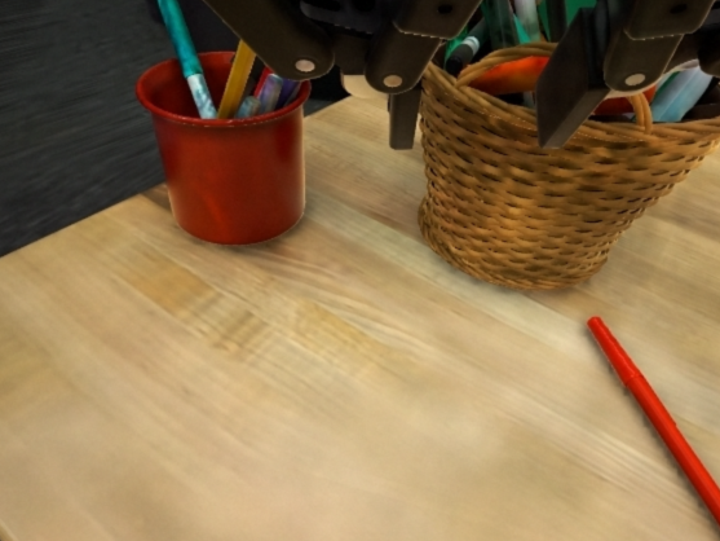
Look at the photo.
The camera is separated from the red cup near (260, 174) by 289 mm.
In this photo, of the black pen near (480, 35) and the red pen near (692, 466), the more distant one is the black pen.
The brown wicker basket near (473, 159) and the black pen near (480, 35) sit about 67 mm from each other.
The brown wicker basket near (473, 159) has a depth from the camera of 248 mm.
Comparing point (526, 333) with point (617, 140), the object at greater depth is point (526, 333).
